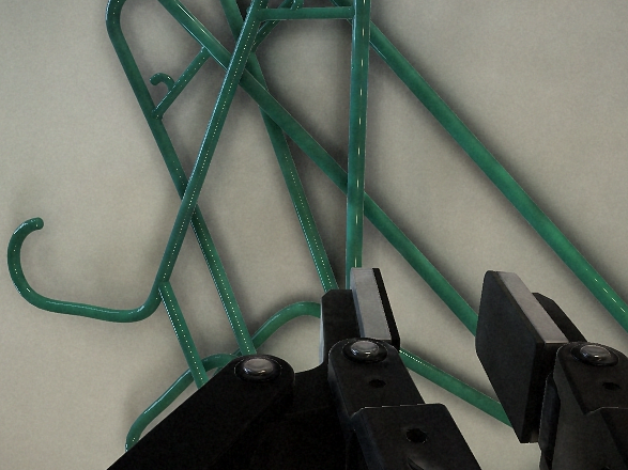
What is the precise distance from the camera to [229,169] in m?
0.414

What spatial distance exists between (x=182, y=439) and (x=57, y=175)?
393 mm

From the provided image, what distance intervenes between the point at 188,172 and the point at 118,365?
0.142 m

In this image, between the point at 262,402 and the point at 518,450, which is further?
the point at 518,450

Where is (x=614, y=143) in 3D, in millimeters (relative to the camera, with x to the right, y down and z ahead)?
(142, -43, 343)

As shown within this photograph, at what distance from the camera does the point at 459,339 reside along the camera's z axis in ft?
1.267

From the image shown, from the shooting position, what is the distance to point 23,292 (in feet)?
1.464

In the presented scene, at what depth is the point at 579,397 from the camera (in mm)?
112

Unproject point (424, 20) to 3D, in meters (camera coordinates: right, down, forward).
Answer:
(0.055, -0.108, 0.362)

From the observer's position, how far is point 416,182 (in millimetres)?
378

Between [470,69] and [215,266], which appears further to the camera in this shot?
[215,266]

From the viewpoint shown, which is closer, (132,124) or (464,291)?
(464,291)

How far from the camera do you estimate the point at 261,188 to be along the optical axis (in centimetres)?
40.9

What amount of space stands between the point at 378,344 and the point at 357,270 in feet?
0.126

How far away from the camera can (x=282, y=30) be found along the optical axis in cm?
38.8

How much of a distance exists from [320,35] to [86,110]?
0.521ft

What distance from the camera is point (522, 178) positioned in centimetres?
36.0
